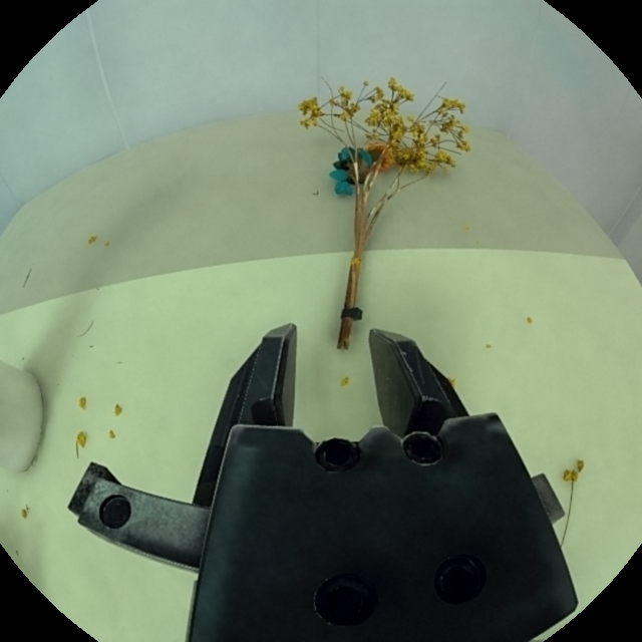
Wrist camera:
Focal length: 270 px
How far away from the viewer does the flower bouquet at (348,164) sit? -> Looks like 20.1 cm.
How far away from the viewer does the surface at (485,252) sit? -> Looks like 18.0 cm.
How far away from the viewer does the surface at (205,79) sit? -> Looks like 29.5 cm.
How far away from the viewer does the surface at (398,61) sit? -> Looks like 29.7 cm.
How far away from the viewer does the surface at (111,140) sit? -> Looks like 33.3 cm.
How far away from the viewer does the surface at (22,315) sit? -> Looks like 15.5 cm.
